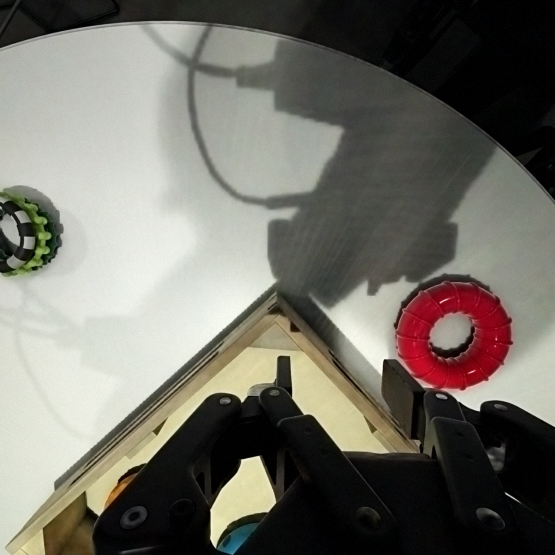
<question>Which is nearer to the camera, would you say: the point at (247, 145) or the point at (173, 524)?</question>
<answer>The point at (173, 524)</answer>
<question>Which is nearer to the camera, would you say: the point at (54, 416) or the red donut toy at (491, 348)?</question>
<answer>The red donut toy at (491, 348)</answer>
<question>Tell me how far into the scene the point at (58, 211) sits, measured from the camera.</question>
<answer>About 25.3 centimeters</answer>
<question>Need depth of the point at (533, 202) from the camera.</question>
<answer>About 25.0 centimeters</answer>
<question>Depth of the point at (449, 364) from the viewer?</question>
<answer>About 25.1 centimeters</answer>
